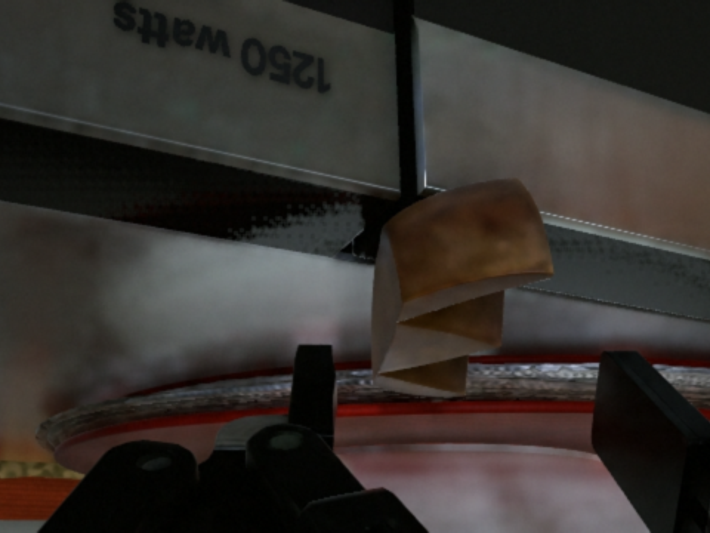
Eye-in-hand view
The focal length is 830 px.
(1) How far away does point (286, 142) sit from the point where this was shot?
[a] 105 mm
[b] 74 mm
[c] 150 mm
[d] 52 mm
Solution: c
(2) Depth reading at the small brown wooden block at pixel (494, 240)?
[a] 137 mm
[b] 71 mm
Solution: a
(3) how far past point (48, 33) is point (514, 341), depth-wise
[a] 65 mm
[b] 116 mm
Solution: b
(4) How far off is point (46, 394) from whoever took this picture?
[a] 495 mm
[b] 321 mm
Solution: b
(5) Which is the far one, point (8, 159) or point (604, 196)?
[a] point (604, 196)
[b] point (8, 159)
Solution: a
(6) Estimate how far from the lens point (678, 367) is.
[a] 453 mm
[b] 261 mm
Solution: b
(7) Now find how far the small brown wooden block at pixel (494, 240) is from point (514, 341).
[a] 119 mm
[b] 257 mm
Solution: a
